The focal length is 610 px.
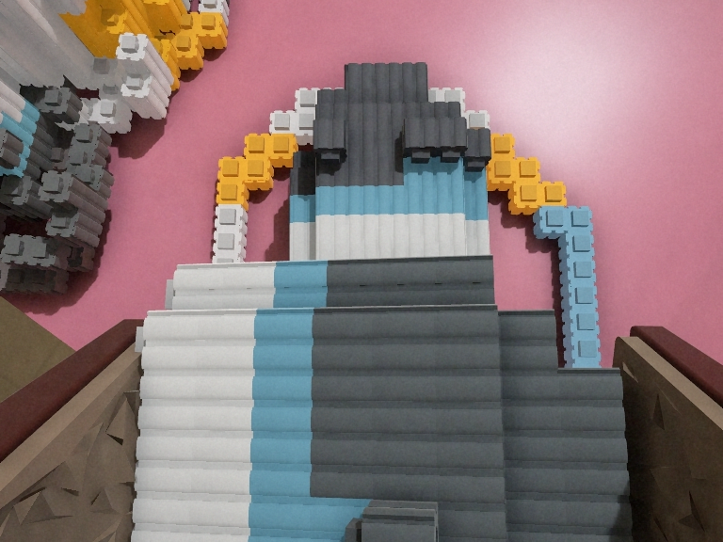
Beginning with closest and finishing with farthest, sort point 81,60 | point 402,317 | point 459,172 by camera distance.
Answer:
point 402,317 → point 459,172 → point 81,60

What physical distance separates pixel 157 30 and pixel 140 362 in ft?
0.375

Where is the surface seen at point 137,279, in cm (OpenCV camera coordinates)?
(-5.3, 0.2, 14.4)

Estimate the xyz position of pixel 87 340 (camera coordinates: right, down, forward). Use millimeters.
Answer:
(-64, 16, 142)

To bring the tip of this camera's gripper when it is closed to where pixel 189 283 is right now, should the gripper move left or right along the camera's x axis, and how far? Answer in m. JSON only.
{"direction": "left", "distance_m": 0.022}

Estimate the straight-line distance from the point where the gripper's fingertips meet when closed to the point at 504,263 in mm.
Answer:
82

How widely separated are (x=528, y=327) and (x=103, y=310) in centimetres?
11.4

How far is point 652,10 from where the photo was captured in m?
0.155

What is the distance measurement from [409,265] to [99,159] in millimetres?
106

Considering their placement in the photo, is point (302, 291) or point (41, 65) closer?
point (302, 291)

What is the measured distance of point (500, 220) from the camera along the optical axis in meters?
0.146

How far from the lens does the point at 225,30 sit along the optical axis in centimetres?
15.3

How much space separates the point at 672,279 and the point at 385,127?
3.06 inches

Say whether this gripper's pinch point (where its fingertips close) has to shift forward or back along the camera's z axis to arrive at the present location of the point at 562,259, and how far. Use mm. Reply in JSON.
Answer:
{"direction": "forward", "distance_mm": 72}

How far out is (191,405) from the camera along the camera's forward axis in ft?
0.191

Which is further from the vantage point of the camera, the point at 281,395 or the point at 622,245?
the point at 622,245

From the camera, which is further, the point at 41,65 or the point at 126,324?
the point at 41,65

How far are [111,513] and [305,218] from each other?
0.253ft

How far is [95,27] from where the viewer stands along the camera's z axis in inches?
5.19

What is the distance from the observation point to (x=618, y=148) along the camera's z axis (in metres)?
0.149

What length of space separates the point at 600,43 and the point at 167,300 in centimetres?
13.3

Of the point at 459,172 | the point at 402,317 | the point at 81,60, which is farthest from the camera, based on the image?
the point at 81,60

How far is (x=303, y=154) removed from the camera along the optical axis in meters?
0.130

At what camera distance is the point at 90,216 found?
0.131 meters

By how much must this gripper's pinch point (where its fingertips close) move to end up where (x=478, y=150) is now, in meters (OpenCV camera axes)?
(0.020, -0.041, 0.049)

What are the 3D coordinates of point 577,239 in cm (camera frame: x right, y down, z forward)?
(4.8, -0.7, 13.7)

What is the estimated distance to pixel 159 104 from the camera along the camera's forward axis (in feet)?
0.467
